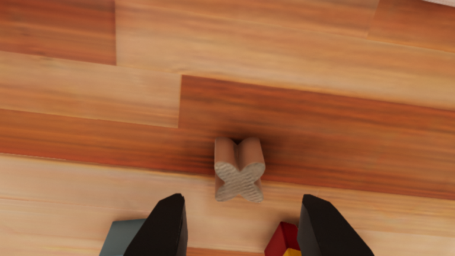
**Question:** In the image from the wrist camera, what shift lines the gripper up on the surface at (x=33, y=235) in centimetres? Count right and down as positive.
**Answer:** -13.3, 5.8

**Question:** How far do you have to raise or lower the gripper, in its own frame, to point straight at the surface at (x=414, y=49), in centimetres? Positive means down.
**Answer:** -6.1

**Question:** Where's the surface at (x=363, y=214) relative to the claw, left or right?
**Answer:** right

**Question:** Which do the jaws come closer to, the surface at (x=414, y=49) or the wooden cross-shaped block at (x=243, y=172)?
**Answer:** wooden cross-shaped block at (x=243, y=172)

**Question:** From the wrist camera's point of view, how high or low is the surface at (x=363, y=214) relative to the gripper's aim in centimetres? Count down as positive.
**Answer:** 4.5

